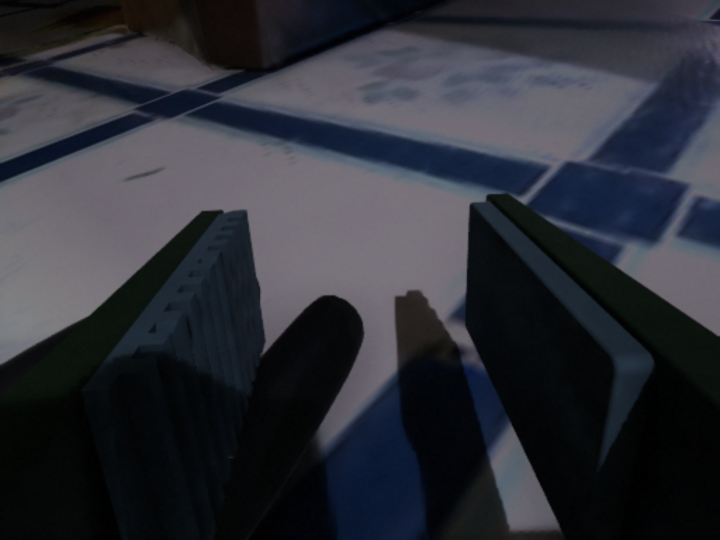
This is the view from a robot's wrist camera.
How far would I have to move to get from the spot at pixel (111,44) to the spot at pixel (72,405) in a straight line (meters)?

Roughly 0.511 m

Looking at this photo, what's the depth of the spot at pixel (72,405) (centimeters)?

Roughly 3.4 cm

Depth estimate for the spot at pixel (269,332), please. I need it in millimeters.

Roughly 118 mm

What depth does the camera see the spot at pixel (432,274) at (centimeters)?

Roughly 12.9 cm

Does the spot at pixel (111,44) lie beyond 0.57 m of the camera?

No

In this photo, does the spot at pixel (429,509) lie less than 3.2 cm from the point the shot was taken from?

No

